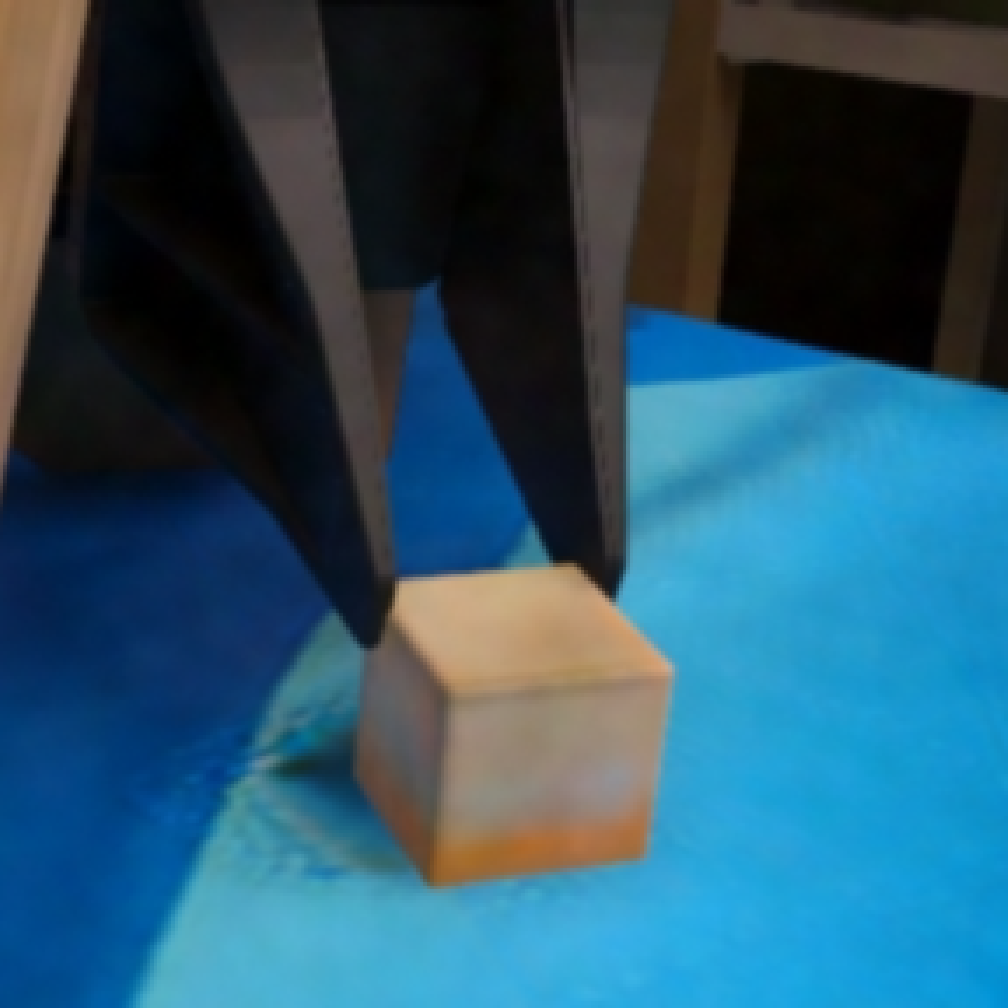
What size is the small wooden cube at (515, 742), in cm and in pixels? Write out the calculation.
True size ~ 4.0 cm
Endpoints: (500, 571), (528, 874)
Apparent size = sqrt((528 - 500)**2 + (874 - 571)**2) = 304 px
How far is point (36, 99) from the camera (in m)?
0.146
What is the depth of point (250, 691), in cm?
29.8
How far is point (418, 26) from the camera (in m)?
0.294
